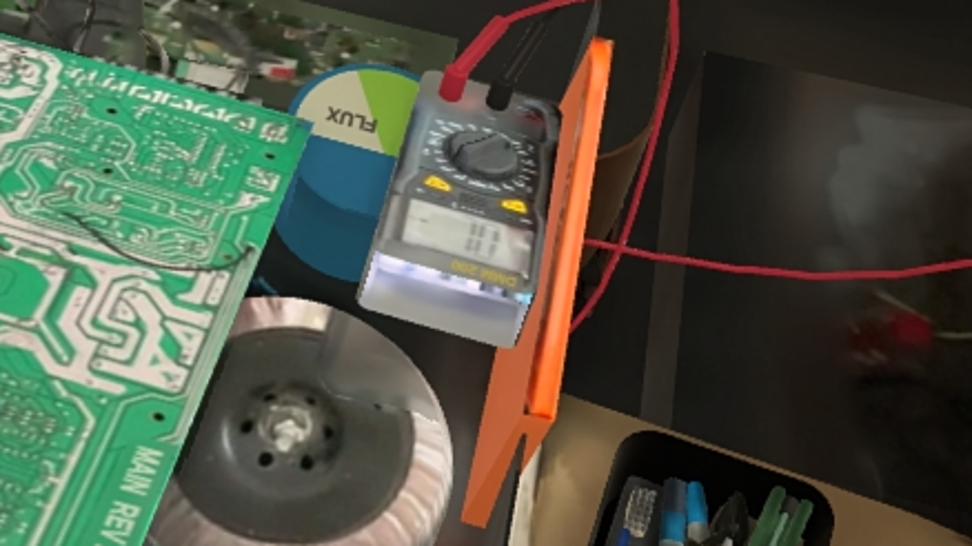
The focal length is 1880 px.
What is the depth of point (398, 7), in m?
0.865
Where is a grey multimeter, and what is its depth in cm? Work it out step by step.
Position in the image: (480, 285)
Opposite edges: (388, 186), (545, 231)
Size in the image = √((545 − 388)² + (231 − 186)²) = 163 px
Real size ≈ 6.3 cm
Distance from the camera = focal length × real size ÷ size in the image = 1880 × 6.3 ÷ 163 = 72.7 cm
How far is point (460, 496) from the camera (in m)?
0.756
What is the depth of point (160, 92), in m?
0.790
